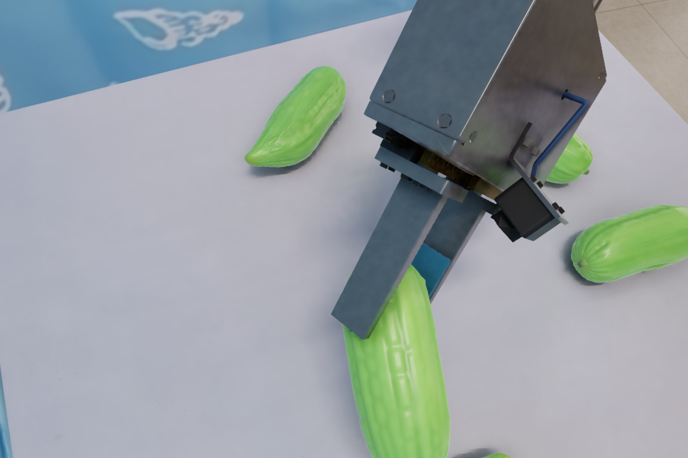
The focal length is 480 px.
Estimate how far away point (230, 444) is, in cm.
33.1
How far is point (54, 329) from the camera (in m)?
0.360
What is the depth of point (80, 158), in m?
0.428
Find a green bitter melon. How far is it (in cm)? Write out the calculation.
Location: (402, 432)
Edge pixels: (354, 395), (444, 380)
Span in pixels = √((444 − 354)² + (395 − 380)²) = 91 px
Actual span ≈ 4.7 cm
Depth = focal length × actual span / span in pixels = 480 × 4.7 / 91 = 24.8 cm
